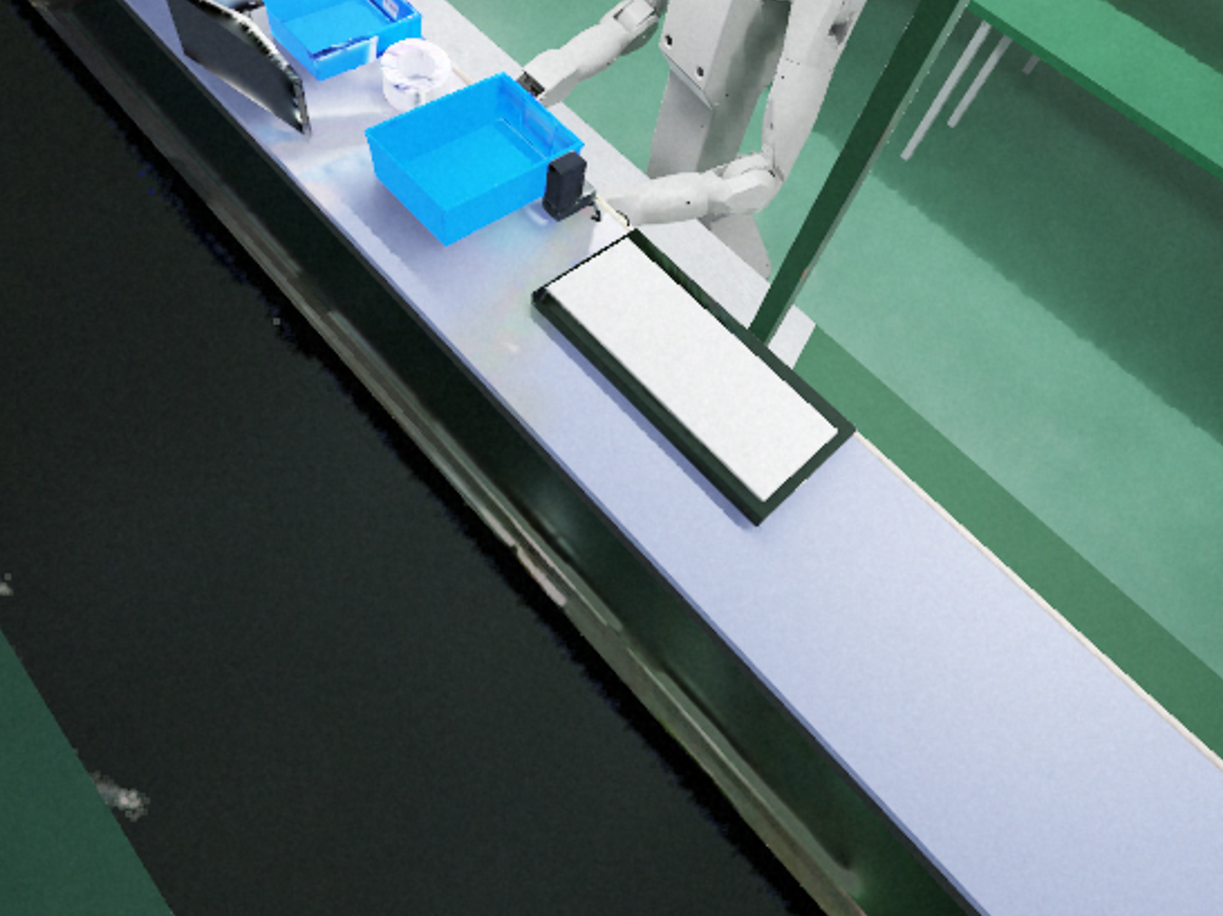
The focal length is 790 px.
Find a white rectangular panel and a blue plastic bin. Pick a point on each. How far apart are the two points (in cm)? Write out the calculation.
White rectangular panel: pixel (717, 415), depth ≈ 126.7 cm
Blue plastic bin: pixel (458, 164), depth ≈ 151.1 cm
Gap across the image ≈ 66.0 cm
Depth gap = 151.1 - 126.7 = 24.4 cm
Total distance = √(gap across the image² + depth gap²) = √(66.0² + 24.4²) = 70.4 cm
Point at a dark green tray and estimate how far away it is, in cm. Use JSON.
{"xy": [641, 402], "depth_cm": 127.1}
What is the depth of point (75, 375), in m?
1.59
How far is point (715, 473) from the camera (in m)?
1.22
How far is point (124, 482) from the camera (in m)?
1.50
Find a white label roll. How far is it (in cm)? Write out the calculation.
Location: (413, 57)
Edges: (383, 76), (450, 76)
Apparent size = 450 - 383 = 67 px
Physical size ≈ 12.6 cm
Distance = focal length · physical size / apparent size = 790 · 12.6 / 67 = 148.6 cm
